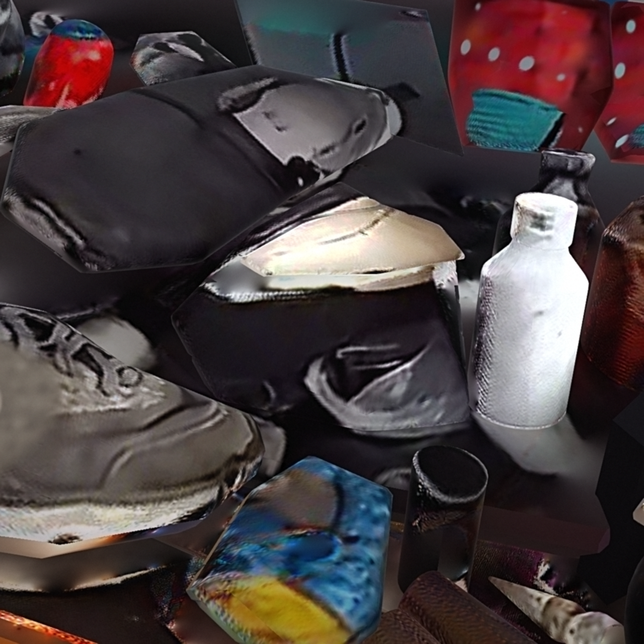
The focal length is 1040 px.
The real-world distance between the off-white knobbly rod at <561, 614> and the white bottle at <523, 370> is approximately 10.8 cm.
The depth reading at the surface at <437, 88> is 60.2 cm.
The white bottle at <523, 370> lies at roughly 45.6 cm from the camera.
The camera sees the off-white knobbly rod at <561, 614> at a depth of 39.9 cm.
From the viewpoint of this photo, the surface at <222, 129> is 53.7 cm away.
